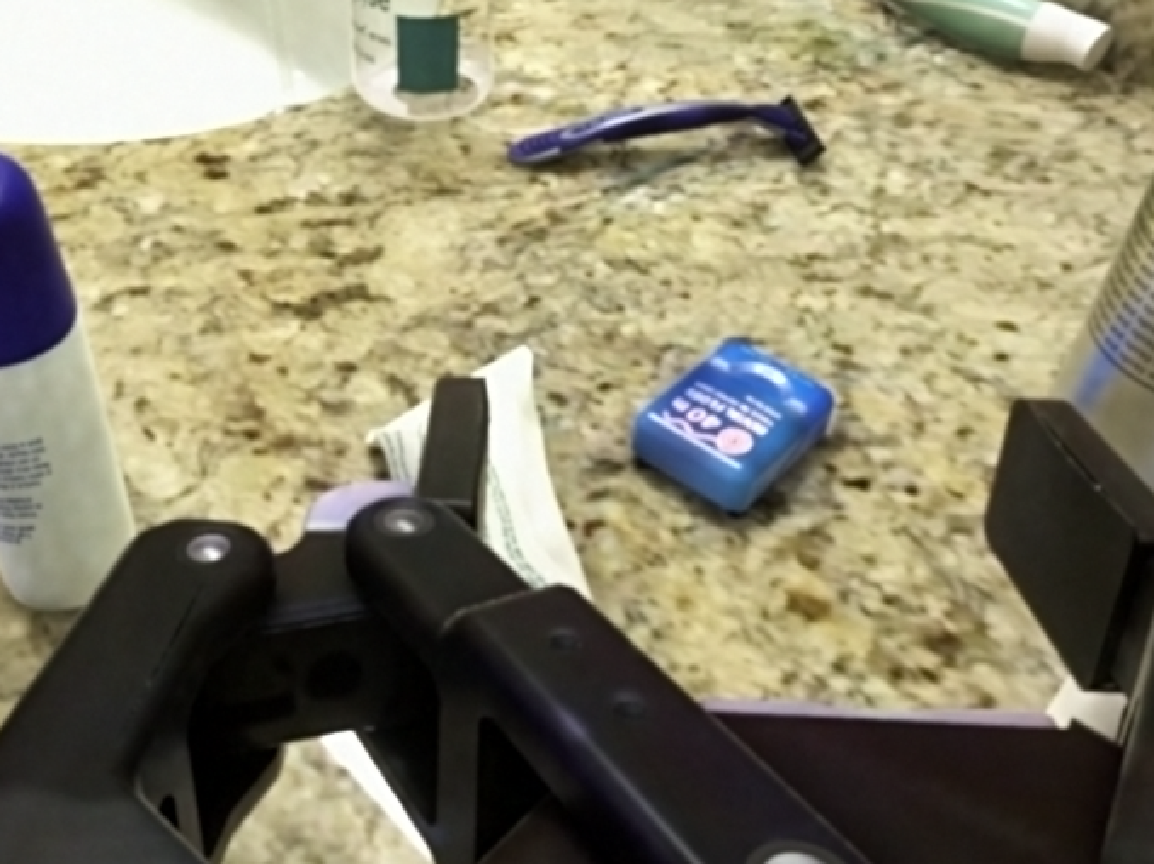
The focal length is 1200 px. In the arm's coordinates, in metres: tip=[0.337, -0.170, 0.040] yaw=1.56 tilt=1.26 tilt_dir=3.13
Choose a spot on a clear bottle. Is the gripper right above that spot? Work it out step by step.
Clear bottle: at (409, 26)
Spot straight below the gripper: (632, 859)
Error right in the image ≈ -0.077 m
Error up in the image ≈ 0.310 m
Image right, in the arm's axes = (cos(yaw), sin(yaw)) = (cos(1.56), sin(1.56)) = (0.011, 1.000)
Image up, in the arm's axes = (-sin(yaw), cos(yaw)) = (-1.000, 0.011)
Move = error right × image right + error up × image up = -0.077 × (0.011, 1.000) + 0.310 × (-1.000, 0.011) = (-0.311, -0.074) m
Target = tip + move = (0.337, -0.170) + (-0.311, -0.074) = (0.026, -0.244) m
Distance to move = √((-0.311)² + (-0.074)²) = 0.320 m
Lined up (within 0.02 m)? 0.320 ≥ 0.02, so no
